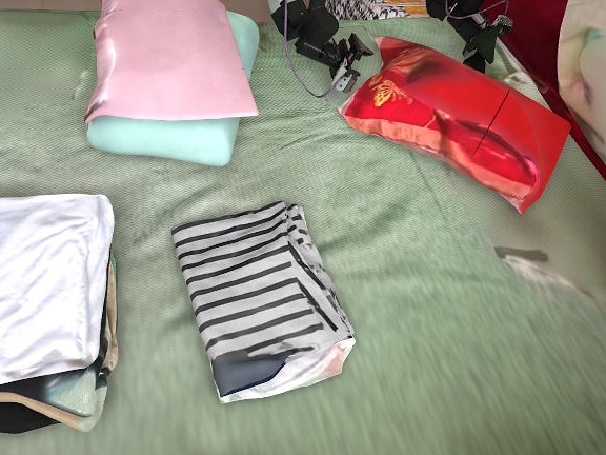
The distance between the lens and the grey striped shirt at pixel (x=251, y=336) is 85 centimeters.
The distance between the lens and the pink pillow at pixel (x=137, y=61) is 101 centimeters.
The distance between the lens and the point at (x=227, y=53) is 112 centimeters.
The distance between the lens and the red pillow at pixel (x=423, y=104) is 122 centimeters.
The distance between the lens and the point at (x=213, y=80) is 104 centimeters.
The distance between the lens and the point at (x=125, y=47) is 103 centimeters.
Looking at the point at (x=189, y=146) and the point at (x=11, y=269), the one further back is the point at (x=189, y=146).
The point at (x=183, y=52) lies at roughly 105 centimeters from the camera.
